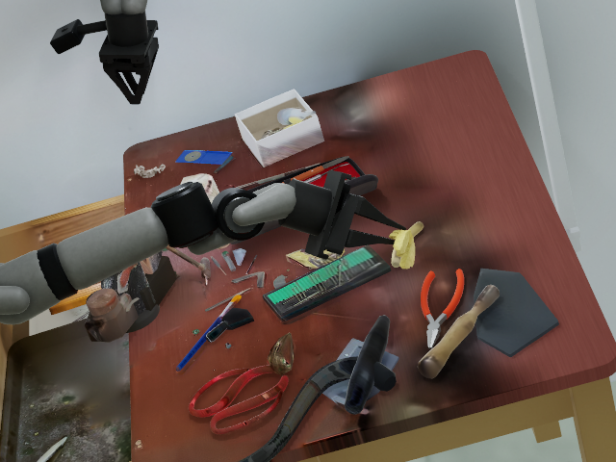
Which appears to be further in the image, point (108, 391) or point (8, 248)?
point (8, 248)

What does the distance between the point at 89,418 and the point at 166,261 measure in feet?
0.900

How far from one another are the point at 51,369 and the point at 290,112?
506 mm

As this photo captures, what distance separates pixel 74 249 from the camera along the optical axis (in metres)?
1.782

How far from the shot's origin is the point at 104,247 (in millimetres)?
1779

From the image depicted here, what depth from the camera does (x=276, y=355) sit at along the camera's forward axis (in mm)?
1865

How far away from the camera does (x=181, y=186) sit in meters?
1.799

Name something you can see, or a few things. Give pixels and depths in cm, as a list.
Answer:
- green bur holder tray (315, 283): 198.0 cm
- dark grey slab (497, 325): 182.2 cm
- white open box (300, 132): 223.8 cm

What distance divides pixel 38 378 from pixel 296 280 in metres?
0.483

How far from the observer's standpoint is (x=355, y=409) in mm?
1751

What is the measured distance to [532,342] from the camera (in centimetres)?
179.3

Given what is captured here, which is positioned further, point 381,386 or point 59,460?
point 59,460

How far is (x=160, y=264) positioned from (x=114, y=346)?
288 mm

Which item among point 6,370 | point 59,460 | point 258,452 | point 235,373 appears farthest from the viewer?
point 6,370

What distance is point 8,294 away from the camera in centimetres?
176.5

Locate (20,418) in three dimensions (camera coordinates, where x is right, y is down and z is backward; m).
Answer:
(-0.401, 0.261, -2.197)

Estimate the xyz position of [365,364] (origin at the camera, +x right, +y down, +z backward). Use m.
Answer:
(0.065, 0.152, -1.790)

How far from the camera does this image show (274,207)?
1791 millimetres
